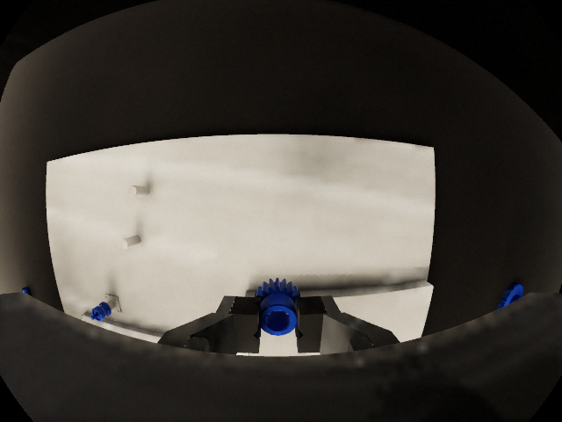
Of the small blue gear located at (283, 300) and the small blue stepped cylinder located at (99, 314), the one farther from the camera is the small blue stepped cylinder.
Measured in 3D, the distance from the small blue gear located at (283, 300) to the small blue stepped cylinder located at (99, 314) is 16.7 cm.
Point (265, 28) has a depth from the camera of 14.9 cm.
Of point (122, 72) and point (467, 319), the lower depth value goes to point (122, 72).
